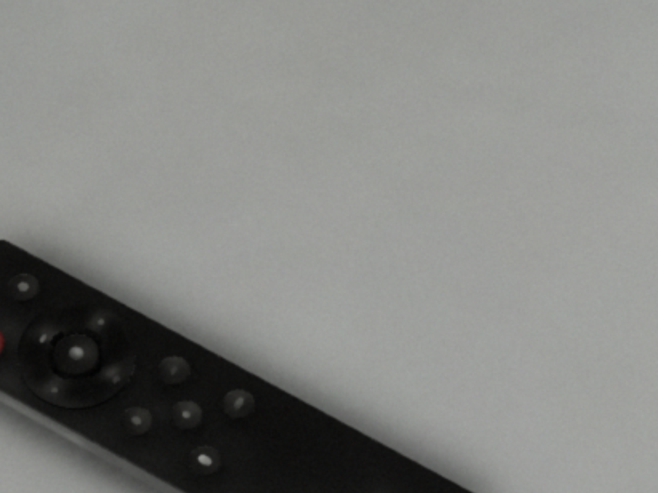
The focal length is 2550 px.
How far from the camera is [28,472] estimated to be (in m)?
0.67

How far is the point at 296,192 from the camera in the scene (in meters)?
0.72

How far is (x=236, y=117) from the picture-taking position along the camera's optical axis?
28.70 inches

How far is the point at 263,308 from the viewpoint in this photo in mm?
700

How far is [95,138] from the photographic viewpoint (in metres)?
0.72

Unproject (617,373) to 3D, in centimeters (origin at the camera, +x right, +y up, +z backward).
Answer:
(7.8, -3.4, -69.6)

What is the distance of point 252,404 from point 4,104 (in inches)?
4.92

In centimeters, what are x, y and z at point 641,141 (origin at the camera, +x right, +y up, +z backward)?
(8.9, 3.0, -73.2)

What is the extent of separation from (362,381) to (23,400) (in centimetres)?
9.2

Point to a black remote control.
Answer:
[111, 370]

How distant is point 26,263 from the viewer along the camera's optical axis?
687 millimetres

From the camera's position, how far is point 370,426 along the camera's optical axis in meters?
0.68

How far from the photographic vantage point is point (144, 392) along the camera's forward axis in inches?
26.37
